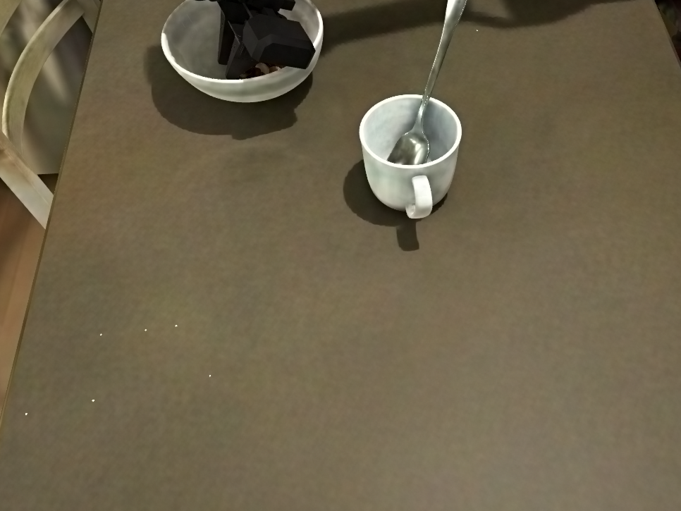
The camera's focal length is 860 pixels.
distance from camera to the spoon seen at (x=419, y=147) ... 792 mm
pixel (x=125, y=475) z-depth ... 658 mm
est. distance the spoon seen at (x=419, y=147) to pixel (x=264, y=284) ... 191 mm
camera-to-pixel (x=220, y=154) distance ... 857 mm
pixel (x=214, y=165) camera range ... 848 mm
nearest to cam (pixel (x=170, y=20)|pixel (x=264, y=284)) ... Pixel (x=264, y=284)
camera-to-pixel (x=242, y=137) distance ... 871 mm
